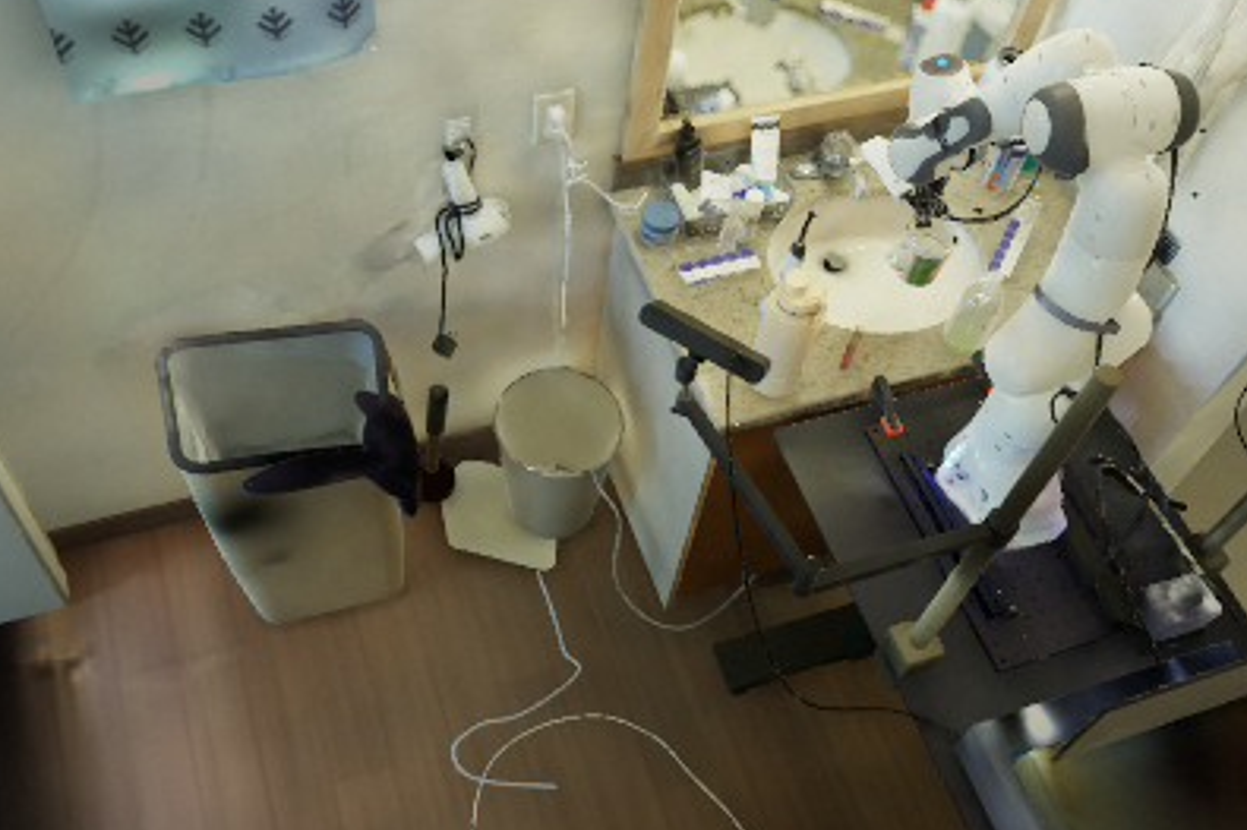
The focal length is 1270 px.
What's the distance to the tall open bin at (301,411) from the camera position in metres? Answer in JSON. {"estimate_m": 2.60}
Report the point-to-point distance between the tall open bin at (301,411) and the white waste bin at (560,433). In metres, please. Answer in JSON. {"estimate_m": 0.62}
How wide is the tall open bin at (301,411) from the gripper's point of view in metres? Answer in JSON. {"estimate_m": 0.41}
